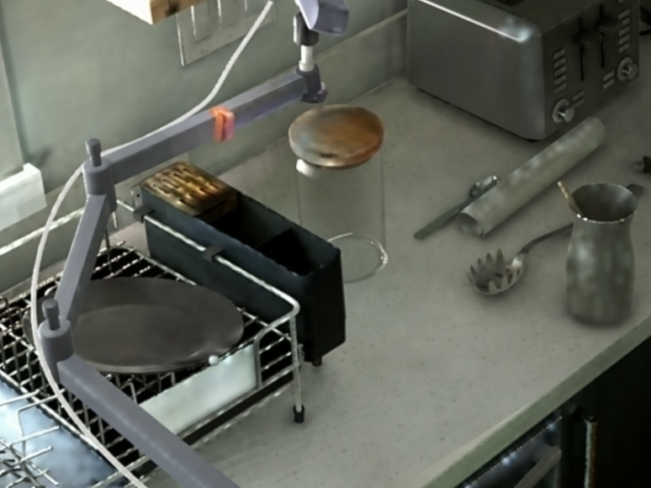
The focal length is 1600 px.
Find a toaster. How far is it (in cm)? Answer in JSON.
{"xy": [478, 30], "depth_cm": 227.2}
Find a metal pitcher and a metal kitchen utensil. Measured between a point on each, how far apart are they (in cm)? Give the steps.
Metal pitcher: at (607, 234), depth ≈ 189.8 cm
Metal kitchen utensil: at (516, 265), depth ≈ 205.8 cm
Offset in the image plane ≈ 10.5 cm
Depth offset = 205.8 - 189.8 = 16.0 cm
Total distance = √(offset in the image plane² + depth offset²) = √(10.5² + 16.0²) = 19.1 cm
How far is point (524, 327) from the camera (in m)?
1.974
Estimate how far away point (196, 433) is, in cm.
175.2
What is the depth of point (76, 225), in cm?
213.5
